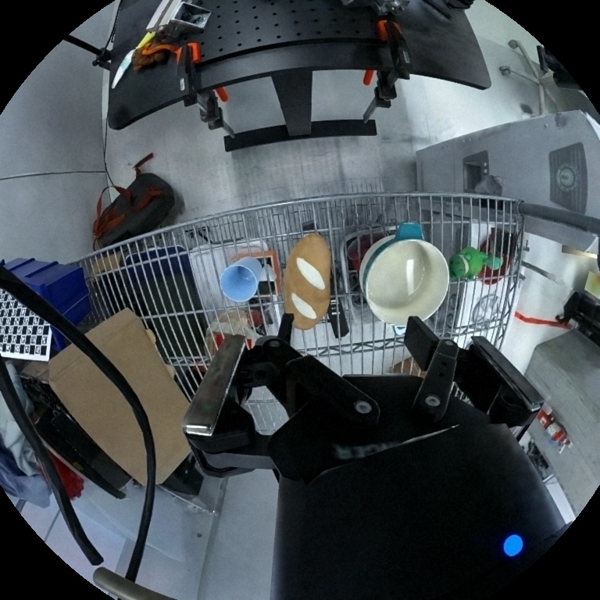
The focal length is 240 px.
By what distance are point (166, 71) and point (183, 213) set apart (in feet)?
2.916

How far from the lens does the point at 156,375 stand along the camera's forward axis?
1.375 feet

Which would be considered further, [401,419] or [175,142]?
[175,142]

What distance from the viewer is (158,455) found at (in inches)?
15.36

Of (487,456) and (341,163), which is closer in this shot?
(487,456)

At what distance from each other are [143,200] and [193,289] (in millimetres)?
437

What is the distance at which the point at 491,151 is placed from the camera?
39.0 cm

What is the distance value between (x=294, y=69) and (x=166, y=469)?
0.766m

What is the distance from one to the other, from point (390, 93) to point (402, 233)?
0.709ft

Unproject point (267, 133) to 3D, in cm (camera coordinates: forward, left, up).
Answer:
(78.2, 12.6, 64.6)

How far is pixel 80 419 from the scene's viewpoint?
0.259 metres

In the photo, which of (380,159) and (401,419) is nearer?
(401,419)

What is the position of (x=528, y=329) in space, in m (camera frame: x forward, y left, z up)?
(1.224, -1.694, -0.217)

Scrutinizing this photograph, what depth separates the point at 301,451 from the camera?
6.1 centimetres

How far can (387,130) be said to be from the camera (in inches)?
32.79

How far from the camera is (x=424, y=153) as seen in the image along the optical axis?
73.9cm

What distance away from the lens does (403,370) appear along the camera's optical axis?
124.9cm
